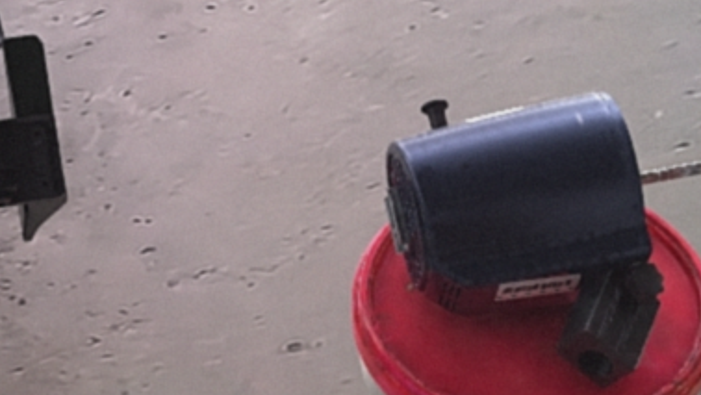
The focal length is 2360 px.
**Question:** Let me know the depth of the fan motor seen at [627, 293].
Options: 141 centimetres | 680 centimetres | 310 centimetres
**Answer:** 141 centimetres

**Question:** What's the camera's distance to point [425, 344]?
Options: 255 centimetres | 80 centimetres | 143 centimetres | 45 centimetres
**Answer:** 143 centimetres

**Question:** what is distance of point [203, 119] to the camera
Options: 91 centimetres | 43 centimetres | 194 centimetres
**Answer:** 194 centimetres

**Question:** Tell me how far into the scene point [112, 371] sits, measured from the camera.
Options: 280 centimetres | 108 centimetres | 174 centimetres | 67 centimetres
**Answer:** 174 centimetres

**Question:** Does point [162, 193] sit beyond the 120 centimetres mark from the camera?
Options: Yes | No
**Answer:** Yes

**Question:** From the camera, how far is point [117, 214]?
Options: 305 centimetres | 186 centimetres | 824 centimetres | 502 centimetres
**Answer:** 186 centimetres

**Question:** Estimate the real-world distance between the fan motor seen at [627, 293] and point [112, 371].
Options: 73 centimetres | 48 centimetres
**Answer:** 48 centimetres

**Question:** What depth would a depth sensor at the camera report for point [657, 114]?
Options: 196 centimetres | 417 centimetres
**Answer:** 196 centimetres

